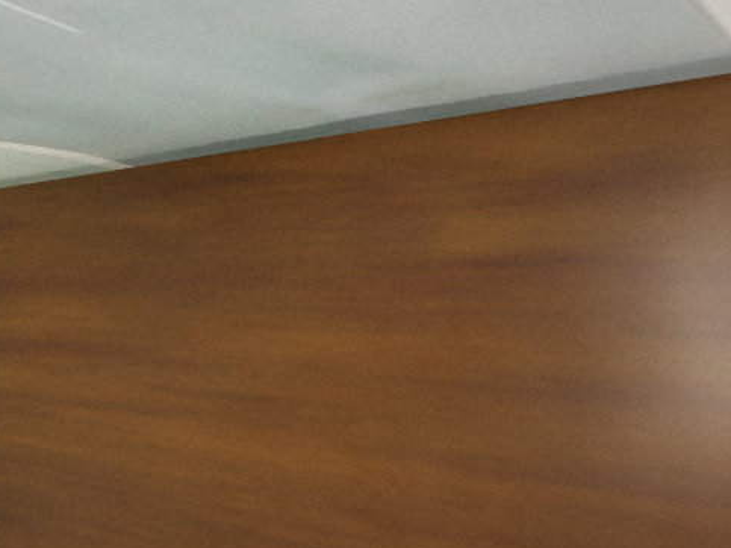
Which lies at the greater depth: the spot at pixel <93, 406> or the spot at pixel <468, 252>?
The spot at pixel <93, 406>.
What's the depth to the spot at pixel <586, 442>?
26.3 cm.
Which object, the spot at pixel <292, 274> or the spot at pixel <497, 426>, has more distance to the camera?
The spot at pixel <292, 274>.
